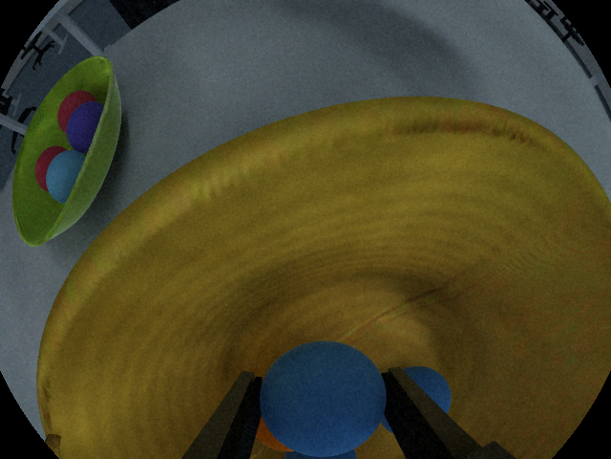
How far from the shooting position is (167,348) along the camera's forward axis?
59 millimetres

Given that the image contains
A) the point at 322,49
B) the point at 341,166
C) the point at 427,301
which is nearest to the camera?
the point at 341,166

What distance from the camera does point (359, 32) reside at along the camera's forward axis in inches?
5.37

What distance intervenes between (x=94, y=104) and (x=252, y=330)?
183 mm

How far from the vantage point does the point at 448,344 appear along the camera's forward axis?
0.11 meters

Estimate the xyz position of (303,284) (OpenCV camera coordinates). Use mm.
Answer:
(-1, 27, 110)

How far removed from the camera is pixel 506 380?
7.7 cm

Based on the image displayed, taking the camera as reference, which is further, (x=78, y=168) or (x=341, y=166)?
(x=78, y=168)

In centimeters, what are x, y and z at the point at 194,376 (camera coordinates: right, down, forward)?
(-5.0, 6.7, 8.2)

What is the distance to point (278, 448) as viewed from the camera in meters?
0.07

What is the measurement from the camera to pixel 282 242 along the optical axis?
5.0cm

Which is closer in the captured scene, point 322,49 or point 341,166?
point 341,166

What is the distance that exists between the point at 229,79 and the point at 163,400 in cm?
18.7

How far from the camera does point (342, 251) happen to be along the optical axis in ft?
0.25

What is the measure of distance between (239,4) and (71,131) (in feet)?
0.61

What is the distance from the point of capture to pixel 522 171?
0.03 metres

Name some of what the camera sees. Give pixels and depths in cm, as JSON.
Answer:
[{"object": "blue ping pong ball", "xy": [346, 401], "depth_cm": 4.4}]

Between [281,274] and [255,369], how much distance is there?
2.74 inches
